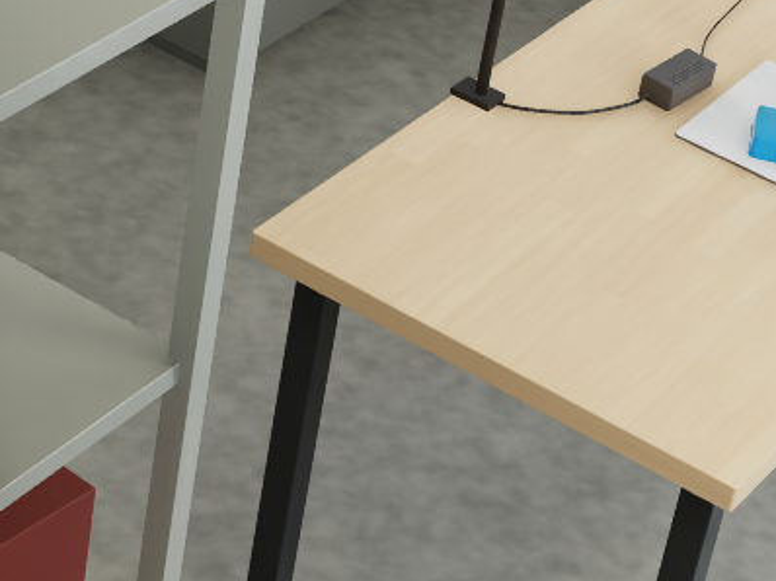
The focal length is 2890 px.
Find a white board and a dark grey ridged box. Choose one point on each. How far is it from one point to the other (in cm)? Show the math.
White board: at (773, 80), depth ≈ 444.7 cm
Dark grey ridged box: at (671, 77), depth ≈ 433.3 cm
Offset in the image plane ≈ 16.3 cm
Depth offset = 444.7 − 433.3 = 11.4 cm
Straight-line distance = √(offset in the image plane² + depth offset²) = √(16.3² + 11.4²) = 19.9 cm
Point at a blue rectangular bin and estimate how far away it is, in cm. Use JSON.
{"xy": [773, 131], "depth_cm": 425.4}
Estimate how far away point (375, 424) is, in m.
4.79
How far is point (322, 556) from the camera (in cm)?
450.0
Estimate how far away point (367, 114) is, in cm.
558.3
